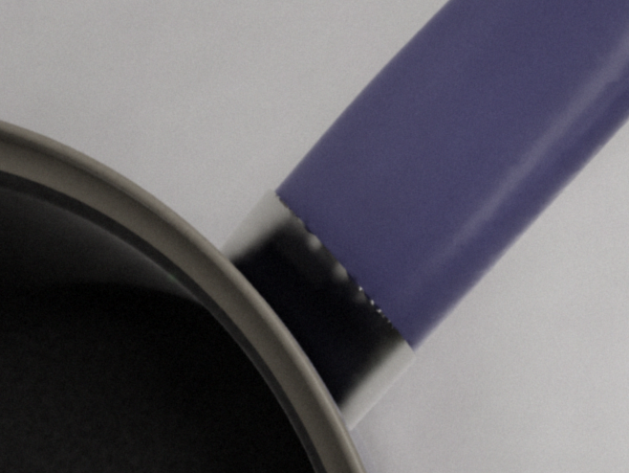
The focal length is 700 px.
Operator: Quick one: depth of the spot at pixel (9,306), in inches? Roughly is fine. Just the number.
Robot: 7
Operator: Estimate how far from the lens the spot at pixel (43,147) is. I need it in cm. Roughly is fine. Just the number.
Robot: 10
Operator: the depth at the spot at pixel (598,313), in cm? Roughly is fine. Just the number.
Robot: 17
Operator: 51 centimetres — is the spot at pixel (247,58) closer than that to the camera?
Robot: Yes.
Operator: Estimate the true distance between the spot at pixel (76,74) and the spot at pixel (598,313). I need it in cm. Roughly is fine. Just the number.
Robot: 16
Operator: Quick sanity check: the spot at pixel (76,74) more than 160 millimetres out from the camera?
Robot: Yes.
